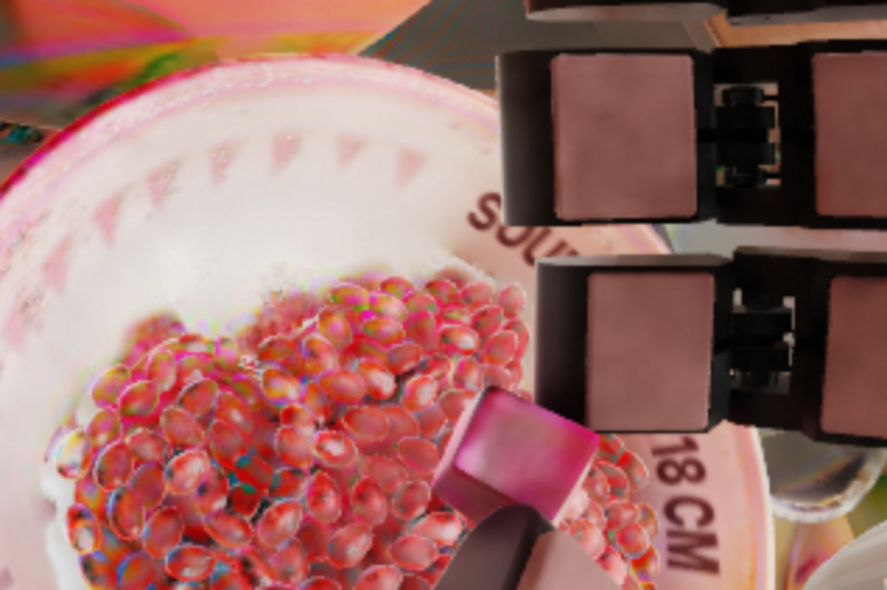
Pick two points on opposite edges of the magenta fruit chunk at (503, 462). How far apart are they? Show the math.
True span ≈ 2.1 cm
Edge pixels: (450, 437), (575, 497)
Span in the image = √((575 − 450)² + (497 − 437)²) = 139 px
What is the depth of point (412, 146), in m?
0.193
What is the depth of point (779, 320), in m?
0.126
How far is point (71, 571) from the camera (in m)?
0.147
